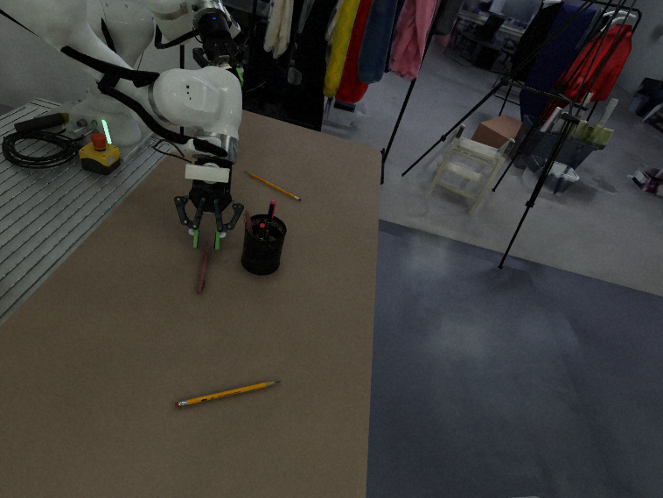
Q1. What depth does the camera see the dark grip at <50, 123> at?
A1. 112.8 centimeters

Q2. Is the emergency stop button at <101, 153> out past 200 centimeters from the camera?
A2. no

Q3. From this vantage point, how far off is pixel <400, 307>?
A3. 202.1 centimeters

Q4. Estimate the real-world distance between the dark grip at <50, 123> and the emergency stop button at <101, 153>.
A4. 24.3 centimeters

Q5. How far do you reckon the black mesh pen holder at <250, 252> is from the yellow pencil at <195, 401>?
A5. 28.9 centimeters

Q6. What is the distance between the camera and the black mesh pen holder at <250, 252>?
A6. 73.9 centimeters

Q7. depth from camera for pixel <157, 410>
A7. 54.3 centimeters

